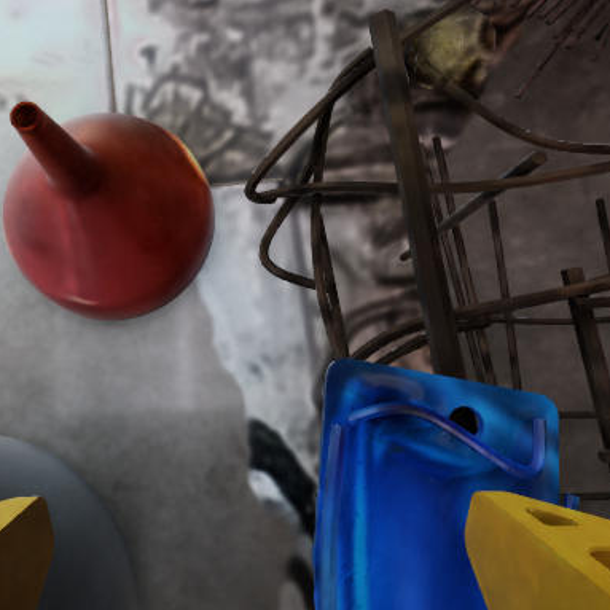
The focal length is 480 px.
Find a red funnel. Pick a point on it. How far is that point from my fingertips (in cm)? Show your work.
Where the fingertips would meet: pixel (254, 516), depth ≈ 9.1 cm
Red funnel: pixel (104, 204), depth ≈ 28.9 cm
Ahead = object depth − fingertip depth = 28.9 − 9.1 = 19.8 cm
Right of the fingertips ≈ -8.4 cm
Down from the fingertips ≈ -10.1 cm
Distance = √(ahead² + right² + down²) = √(19.8² + (-8.4)² + (-10.1)²) = 23.8 cm
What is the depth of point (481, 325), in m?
0.178
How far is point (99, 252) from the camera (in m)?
0.301
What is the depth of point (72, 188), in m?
0.275
